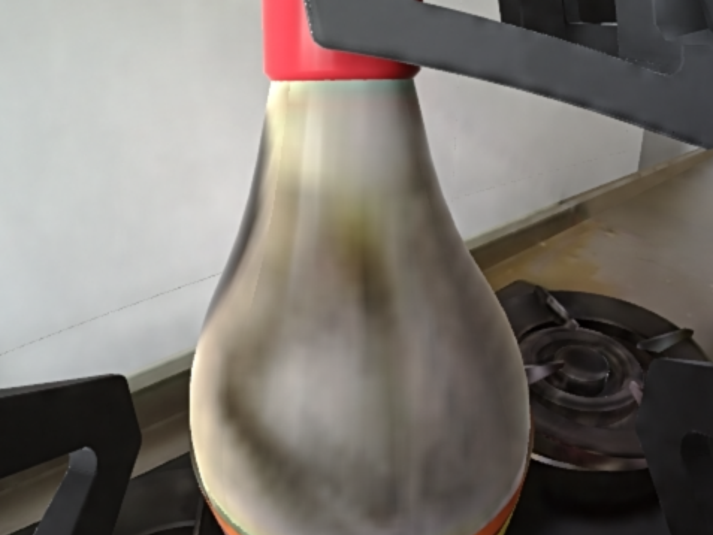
Which way, up or down in the wrist camera picture, should the jaws move so they point straight at the surface at (416, 199)?
[A] up [B] down
Answer:
[A]
How far away along the pointing direction is the red capped bottle seen at (368, 380) from the gripper fingertips?
Answer:
7 mm.
How much reach is still needed along the approach axis to get level with the surface at (416, 199)?
Answer:
20 mm.
Lateral offset, tool tip to the red capped bottle seen at (368, 380)?
Answer:
Left 3 mm.
